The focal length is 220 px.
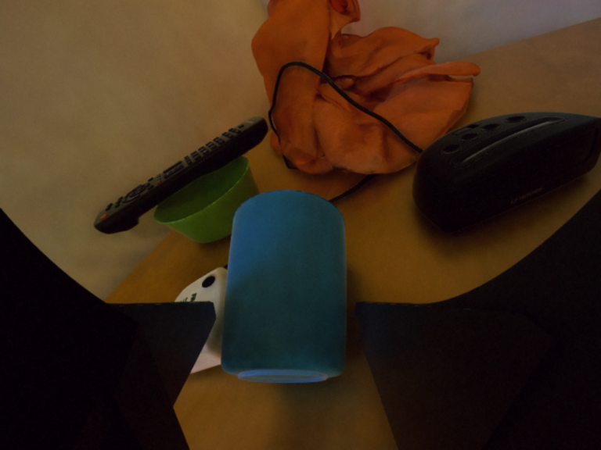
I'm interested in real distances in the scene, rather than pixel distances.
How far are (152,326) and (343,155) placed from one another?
0.615ft

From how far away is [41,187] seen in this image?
8.79 inches

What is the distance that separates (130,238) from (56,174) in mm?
97

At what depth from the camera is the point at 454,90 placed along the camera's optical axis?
245 millimetres

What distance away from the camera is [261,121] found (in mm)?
255

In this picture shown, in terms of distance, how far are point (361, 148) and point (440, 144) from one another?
0.214 feet

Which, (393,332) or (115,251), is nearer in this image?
(393,332)

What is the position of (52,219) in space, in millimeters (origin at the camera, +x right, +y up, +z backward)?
(-258, 6, -230)

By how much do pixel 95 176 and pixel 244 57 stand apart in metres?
0.359

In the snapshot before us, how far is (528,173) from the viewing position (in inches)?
5.13

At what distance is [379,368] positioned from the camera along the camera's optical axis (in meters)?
0.084

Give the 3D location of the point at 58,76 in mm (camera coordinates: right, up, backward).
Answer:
(-252, 154, -230)

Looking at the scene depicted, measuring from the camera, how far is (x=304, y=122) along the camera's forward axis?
0.235 meters

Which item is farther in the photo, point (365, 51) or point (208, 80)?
point (208, 80)

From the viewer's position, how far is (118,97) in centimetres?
27.3

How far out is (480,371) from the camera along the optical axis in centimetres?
3.9

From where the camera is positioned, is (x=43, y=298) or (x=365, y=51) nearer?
(x=43, y=298)
